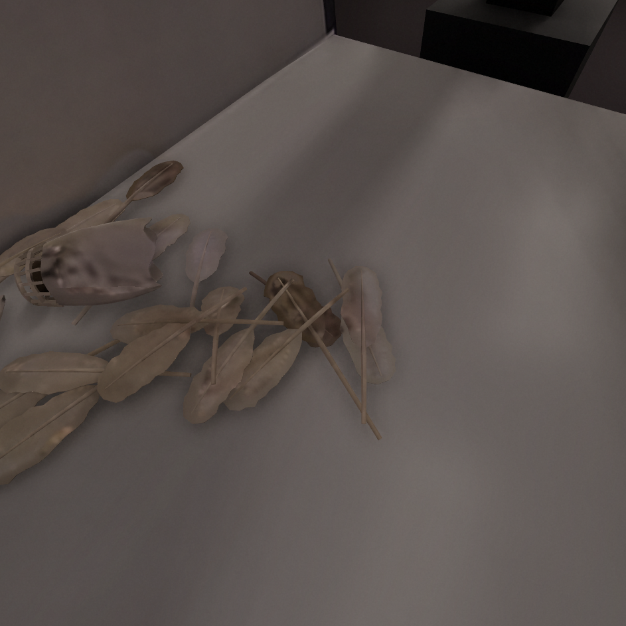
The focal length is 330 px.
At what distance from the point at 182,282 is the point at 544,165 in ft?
0.643

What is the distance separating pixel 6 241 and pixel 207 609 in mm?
170

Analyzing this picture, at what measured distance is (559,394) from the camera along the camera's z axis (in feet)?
0.358

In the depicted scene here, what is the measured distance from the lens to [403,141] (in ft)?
0.610

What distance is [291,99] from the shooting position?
0.217 metres

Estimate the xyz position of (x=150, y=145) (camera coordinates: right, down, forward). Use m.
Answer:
(-0.087, -0.092, 0.193)

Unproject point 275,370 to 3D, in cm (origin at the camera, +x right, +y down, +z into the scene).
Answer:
(-1.2, 2.1, 12.1)

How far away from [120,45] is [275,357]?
16.1 cm

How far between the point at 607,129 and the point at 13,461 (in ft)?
1.047

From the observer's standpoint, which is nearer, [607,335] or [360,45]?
[607,335]

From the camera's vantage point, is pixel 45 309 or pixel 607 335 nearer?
pixel 607 335

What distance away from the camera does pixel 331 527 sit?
0.101 meters

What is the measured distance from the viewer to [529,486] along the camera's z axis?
0.321 feet

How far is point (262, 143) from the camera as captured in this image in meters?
0.196

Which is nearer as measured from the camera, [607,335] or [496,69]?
[607,335]

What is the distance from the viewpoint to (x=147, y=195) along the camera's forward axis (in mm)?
177

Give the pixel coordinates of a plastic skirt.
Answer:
(84, 259)

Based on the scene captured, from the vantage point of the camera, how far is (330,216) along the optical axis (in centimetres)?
16.3
